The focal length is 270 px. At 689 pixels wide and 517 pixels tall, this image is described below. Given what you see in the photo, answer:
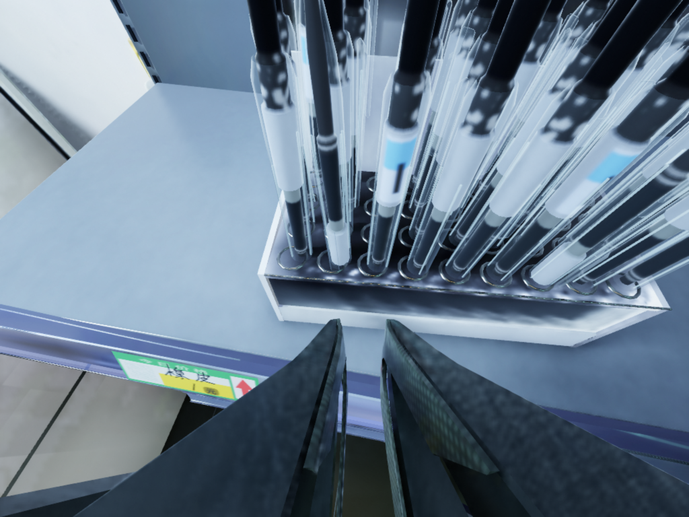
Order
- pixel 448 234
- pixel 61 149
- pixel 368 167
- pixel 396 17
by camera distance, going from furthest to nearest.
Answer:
1. pixel 61 149
2. pixel 368 167
3. pixel 448 234
4. pixel 396 17

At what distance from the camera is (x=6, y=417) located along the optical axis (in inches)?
22.33

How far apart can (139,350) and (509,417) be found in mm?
199

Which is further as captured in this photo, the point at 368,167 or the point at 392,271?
the point at 368,167

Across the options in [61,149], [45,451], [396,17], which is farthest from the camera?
[45,451]

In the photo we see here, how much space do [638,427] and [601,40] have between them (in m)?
0.190

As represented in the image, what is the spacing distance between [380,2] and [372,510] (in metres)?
1.444

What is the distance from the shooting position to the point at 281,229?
0.452ft

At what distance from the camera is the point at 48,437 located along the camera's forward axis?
0.662 meters

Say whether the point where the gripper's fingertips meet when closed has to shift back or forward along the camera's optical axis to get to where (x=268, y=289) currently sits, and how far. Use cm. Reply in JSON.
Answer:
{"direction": "forward", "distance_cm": 4.9}

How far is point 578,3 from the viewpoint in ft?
0.321

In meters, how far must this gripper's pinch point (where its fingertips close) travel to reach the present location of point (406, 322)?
0.077

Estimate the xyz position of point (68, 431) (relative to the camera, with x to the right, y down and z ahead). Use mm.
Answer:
(-728, 456, 712)

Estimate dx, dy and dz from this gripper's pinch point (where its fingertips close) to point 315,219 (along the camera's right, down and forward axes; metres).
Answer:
(-0.020, -0.046, 0.055)

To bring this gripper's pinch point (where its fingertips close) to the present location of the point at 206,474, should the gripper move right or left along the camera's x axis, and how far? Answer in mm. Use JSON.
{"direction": "left", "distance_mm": 18}

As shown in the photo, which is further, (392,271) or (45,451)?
(45,451)

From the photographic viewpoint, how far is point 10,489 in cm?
59.8

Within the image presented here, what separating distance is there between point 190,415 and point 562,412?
1.481 meters

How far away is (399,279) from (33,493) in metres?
0.442

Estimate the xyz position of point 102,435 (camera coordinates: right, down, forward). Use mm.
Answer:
(-739, 539, 822)

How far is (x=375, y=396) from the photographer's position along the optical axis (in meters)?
0.152

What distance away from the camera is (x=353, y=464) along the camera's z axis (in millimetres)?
1129

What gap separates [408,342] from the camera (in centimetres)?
6.5

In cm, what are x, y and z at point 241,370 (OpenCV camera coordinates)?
(-6.1, 6.6, 15.9)

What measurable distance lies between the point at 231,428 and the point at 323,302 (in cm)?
11.6

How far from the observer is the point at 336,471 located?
1116 mm

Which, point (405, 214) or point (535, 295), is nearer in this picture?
point (535, 295)
